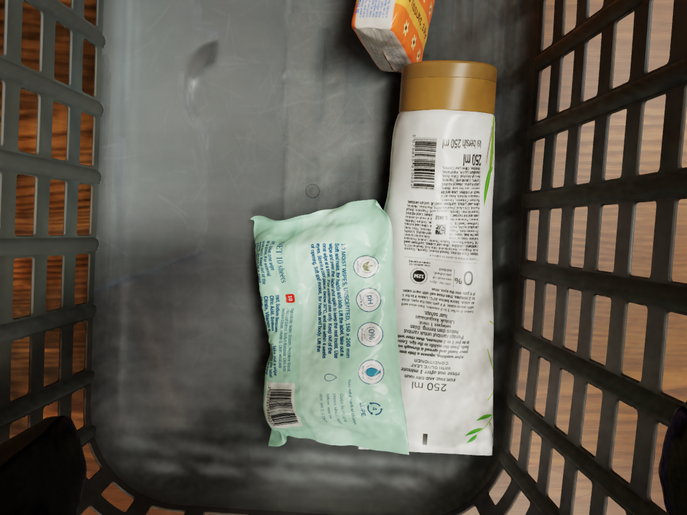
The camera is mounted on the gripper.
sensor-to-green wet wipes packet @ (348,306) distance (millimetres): 280
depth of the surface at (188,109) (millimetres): 307
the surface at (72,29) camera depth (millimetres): 265
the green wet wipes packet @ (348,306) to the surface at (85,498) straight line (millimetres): 164
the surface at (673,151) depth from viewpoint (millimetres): 178
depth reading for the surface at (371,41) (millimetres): 262
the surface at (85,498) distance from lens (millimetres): 276
